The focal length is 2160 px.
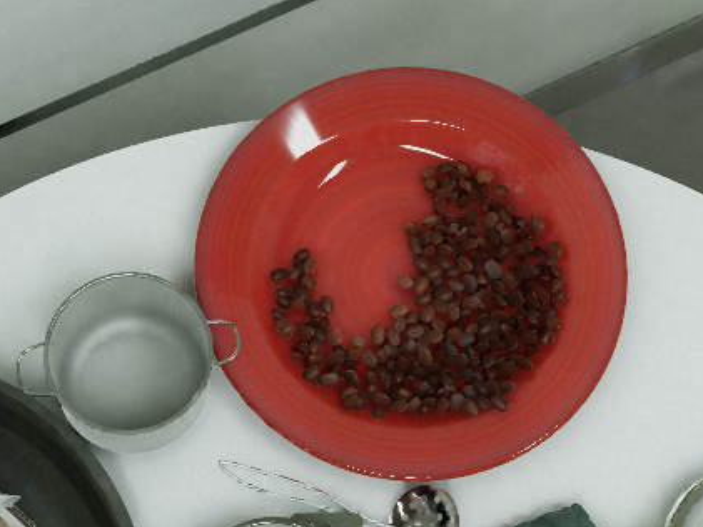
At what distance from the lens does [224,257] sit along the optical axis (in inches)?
50.46

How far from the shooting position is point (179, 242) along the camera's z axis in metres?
1.305

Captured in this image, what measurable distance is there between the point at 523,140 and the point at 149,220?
233 mm

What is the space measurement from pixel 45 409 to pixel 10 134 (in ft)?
1.185

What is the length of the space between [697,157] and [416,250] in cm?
87.9

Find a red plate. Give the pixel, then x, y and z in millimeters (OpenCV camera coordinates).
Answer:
[306, 180], at (-27, -50, 1314)

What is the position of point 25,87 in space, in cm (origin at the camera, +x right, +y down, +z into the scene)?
(-22.1, -11.9, 145.9)

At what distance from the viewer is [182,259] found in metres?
1.301

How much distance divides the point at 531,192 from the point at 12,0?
0.342 metres

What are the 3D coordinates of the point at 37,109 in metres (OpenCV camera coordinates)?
(-0.219, -0.108, 1.500)

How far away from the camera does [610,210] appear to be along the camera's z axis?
1299 mm

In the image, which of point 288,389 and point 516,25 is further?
point 516,25

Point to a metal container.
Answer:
[126,374]

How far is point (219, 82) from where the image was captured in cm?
163.7

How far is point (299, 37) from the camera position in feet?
5.357

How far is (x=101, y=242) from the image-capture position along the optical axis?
130.2cm

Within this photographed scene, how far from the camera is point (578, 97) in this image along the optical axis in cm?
209.8
